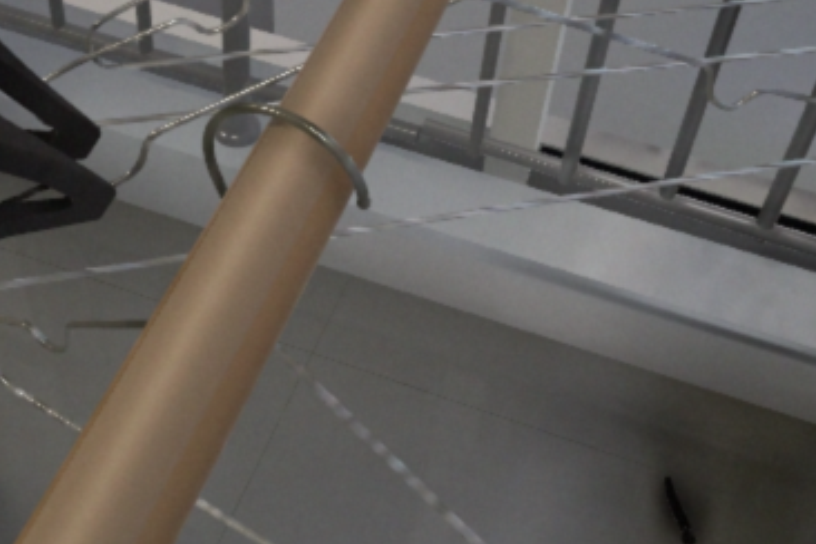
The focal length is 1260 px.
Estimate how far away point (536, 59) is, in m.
1.519
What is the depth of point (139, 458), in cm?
21.9
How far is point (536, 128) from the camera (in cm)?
159.2
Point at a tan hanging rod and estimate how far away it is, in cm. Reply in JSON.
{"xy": [137, 460], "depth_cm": 21.9}
